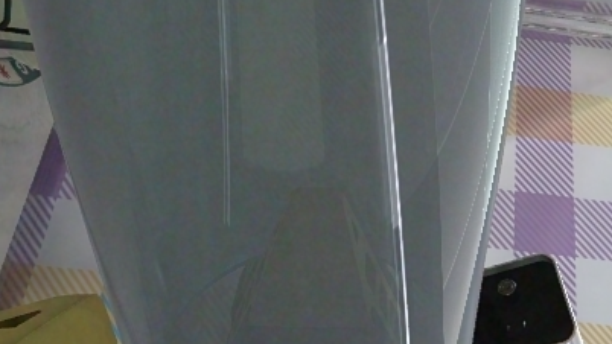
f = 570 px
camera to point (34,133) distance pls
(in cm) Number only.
71.2

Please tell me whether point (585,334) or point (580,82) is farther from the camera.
point (580,82)

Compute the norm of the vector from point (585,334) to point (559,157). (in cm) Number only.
25.3

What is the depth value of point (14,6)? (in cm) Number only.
51.9

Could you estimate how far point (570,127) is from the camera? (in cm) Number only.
80.6

